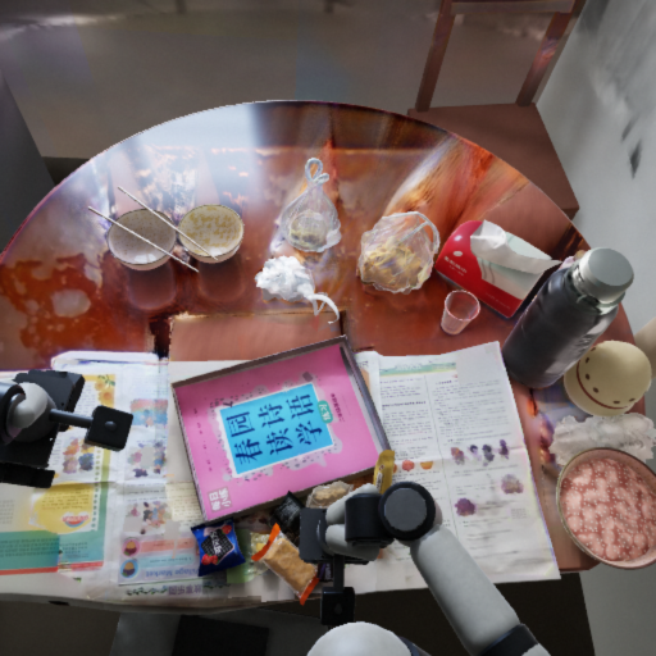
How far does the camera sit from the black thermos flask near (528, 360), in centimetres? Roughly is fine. About 101 cm
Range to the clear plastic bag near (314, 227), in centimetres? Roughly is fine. About 112 cm
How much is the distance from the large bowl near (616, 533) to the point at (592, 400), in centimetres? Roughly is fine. About 21 cm
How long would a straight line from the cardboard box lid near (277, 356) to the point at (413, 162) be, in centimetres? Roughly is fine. About 56 cm
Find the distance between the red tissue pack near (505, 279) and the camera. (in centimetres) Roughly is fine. About 107 cm
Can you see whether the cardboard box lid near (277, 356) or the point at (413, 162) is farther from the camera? The point at (413, 162)
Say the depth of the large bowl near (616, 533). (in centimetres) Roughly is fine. About 92 cm
